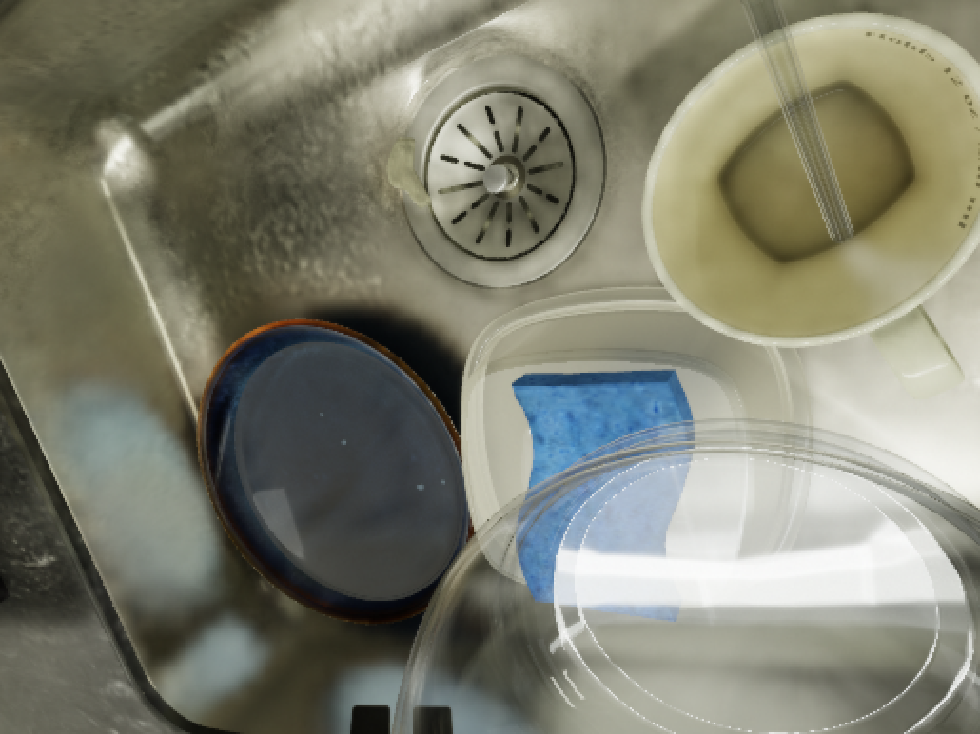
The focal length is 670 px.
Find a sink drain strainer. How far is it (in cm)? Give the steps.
Position in the image: (507, 213)
Endpoints: (428, 174), (572, 174)
Apparent size = 572 - 428 = 144 px
Real size ≈ 8.1 cm
Depth = focal length · real size / apparent size = 670 · 8.1 / 144 = 37.7 cm
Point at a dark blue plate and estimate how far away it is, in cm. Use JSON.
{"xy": [314, 457], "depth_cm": 45.7}
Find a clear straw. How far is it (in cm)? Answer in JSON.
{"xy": [769, 10], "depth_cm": 16.9}
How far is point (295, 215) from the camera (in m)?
0.42
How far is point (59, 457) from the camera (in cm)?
41.2
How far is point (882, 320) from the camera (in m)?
0.20
